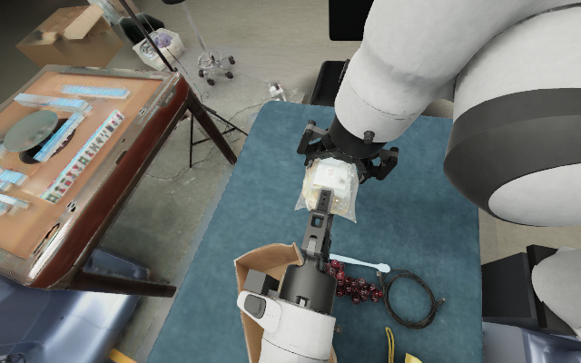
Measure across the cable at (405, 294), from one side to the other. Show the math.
Real span ≈ 11.2 cm
Opposite edges: (389, 314), (420, 278)
Span in pixels = √((420 − 389)² + (314 − 278)²) = 48 px
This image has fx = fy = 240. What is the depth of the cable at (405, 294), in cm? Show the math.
Depth = focal length × real span ÷ span in pixels = 240 × 11.2 ÷ 48 = 56.0 cm
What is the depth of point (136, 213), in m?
1.694
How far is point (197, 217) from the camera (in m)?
1.601
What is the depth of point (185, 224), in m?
1.588
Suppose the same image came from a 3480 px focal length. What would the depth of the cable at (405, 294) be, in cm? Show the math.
Depth = focal length × real span ÷ span in pixels = 3480 × 11.2 ÷ 48 = 812.0 cm
